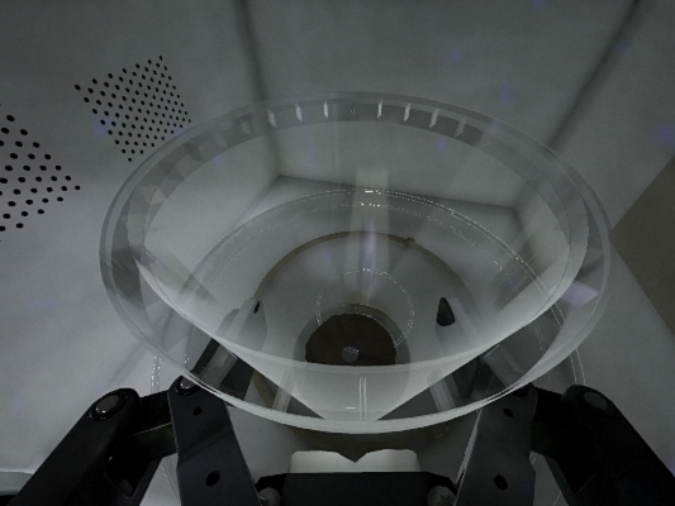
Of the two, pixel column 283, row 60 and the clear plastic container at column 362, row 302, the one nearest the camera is the clear plastic container at column 362, row 302.
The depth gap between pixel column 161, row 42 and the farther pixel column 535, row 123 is five centimetres.
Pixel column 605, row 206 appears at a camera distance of fifteen centimetres.
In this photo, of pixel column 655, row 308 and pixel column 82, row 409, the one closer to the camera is pixel column 655, row 308.
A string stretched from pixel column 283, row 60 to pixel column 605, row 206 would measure twenty-seven centimetres.
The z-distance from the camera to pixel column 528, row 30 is seventeen centimetres.
